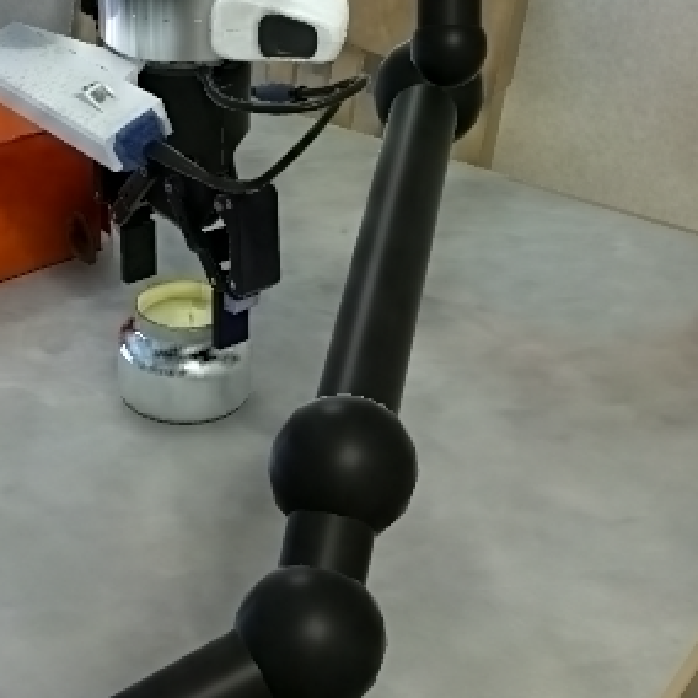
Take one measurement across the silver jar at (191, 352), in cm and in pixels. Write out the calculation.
Actual size ≈ 8.0 cm
Edges: (117, 352), (253, 352)
Size in pixels = 253 − 117 = 136 px
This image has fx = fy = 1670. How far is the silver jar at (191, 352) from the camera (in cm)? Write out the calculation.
Depth = focal length × actual size / size in pixels = 1670 × 8.0 / 136 = 98.2 cm
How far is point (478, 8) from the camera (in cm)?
50.4
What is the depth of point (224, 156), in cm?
89.9
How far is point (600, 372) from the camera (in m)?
1.047
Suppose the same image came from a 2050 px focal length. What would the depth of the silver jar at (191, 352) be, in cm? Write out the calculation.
Depth = focal length × actual size / size in pixels = 2050 × 8.0 / 136 = 120.6 cm
